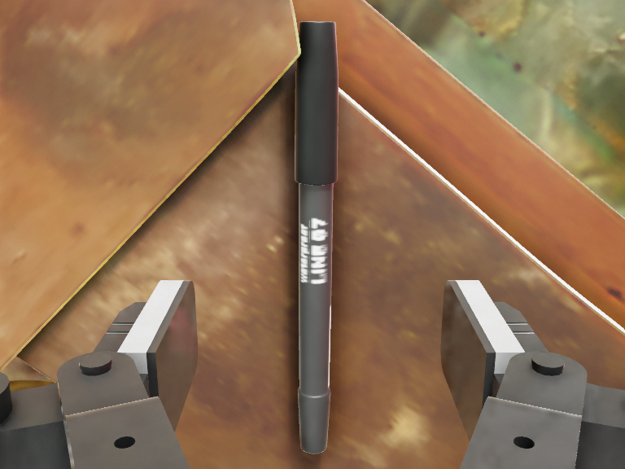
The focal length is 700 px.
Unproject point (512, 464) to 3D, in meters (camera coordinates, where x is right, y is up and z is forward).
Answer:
(0.023, -0.026, 0.081)

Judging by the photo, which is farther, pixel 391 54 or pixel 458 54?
pixel 458 54

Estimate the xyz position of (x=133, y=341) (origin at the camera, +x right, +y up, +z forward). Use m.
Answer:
(-0.031, -0.019, 0.124)

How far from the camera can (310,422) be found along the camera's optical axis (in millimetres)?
236

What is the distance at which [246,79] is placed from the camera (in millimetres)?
201

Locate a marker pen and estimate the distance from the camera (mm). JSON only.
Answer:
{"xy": [309, 314], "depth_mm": 225}

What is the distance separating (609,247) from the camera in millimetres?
253

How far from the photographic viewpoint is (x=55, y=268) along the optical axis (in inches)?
8.60

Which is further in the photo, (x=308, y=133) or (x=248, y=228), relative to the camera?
(x=248, y=228)

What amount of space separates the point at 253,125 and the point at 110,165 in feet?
0.15

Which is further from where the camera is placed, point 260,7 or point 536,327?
point 536,327

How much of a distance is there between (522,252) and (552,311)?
0.02 m

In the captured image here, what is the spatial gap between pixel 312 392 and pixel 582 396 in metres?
0.14

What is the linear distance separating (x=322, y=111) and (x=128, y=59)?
57 mm

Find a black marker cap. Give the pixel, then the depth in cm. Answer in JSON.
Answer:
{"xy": [310, 118], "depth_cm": 20.5}

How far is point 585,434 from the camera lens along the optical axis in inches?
4.24

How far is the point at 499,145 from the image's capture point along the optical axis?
0.800ft

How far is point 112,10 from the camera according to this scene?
197 millimetres

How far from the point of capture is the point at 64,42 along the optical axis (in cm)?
20.0
